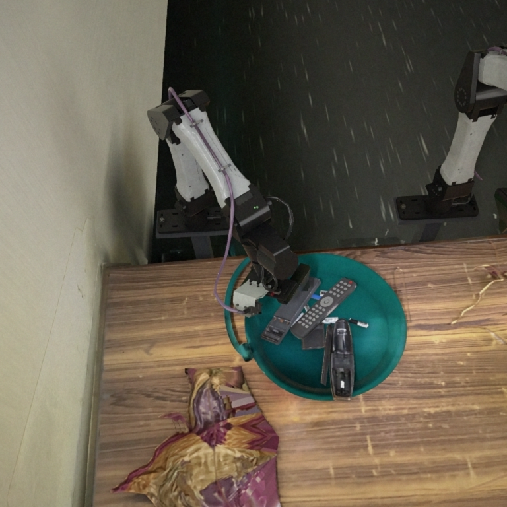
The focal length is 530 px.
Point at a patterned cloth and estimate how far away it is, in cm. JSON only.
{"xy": [225, 449], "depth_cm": 105.8}
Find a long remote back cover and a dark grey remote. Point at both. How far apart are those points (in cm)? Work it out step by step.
Long remote back cover: at (328, 338), depth ≈ 118.9 cm
Dark grey remote: at (278, 322), depth ≈ 121.0 cm
Difference across the image ≈ 11.4 cm
Depth difference = 121.0 − 118.9 = 2.1 cm
Total distance = √(difference across the image² + depth difference²) = √(11.4² + 2.1²) = 11.6 cm
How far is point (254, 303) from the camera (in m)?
1.051
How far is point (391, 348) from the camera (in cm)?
117.1
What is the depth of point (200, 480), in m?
1.020
